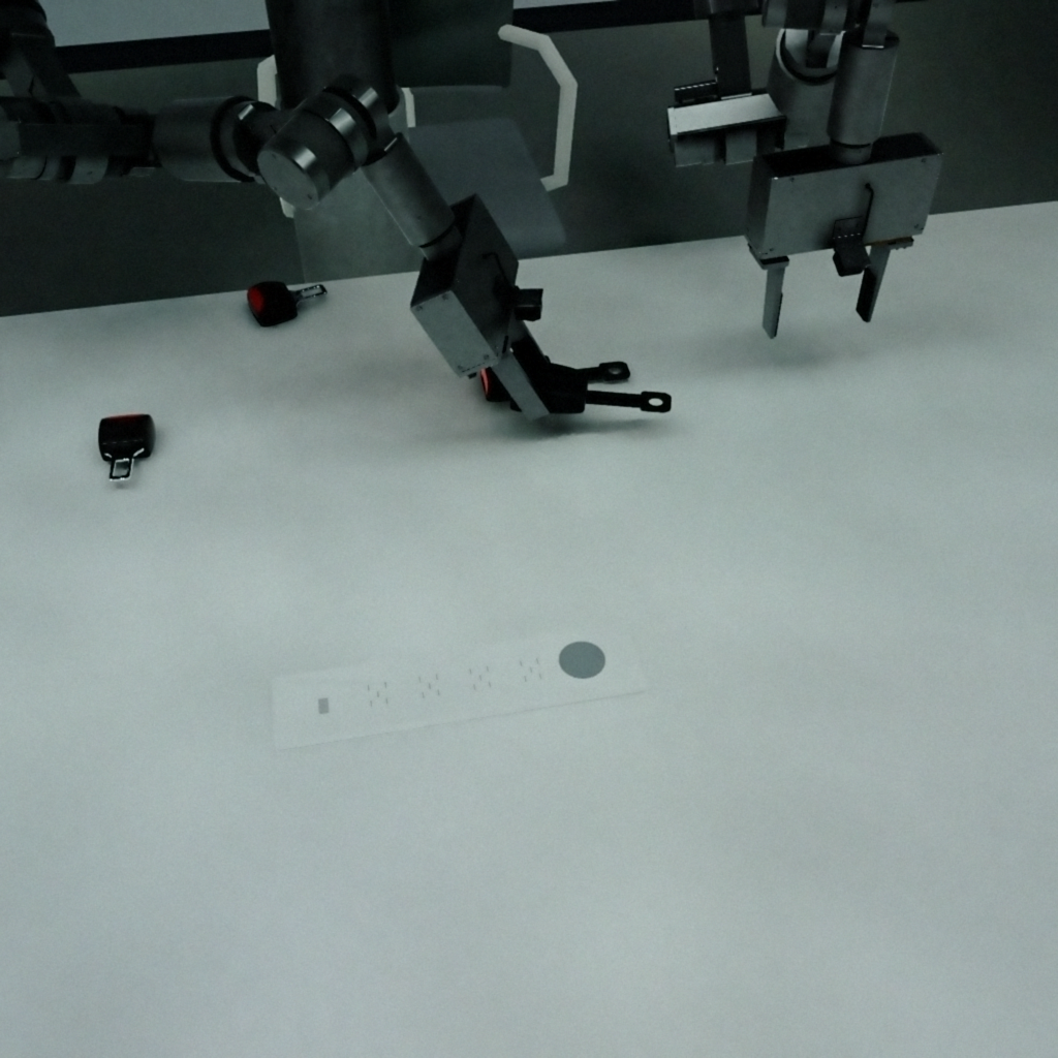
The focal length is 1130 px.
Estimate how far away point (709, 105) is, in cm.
118.4
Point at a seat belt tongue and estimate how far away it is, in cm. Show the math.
Position in the image: (126, 437)
Edge pixels: (99, 449), (153, 445)
Size in the image = √((153 - 99)² + (449 - 445)²) = 54 px
Real size ≈ 5.1 cm
Distance = focal length · real size / size in the image = 1130 · 5.1 / 54 = 106.7 cm
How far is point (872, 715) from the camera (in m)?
0.897
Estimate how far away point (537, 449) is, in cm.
112.3
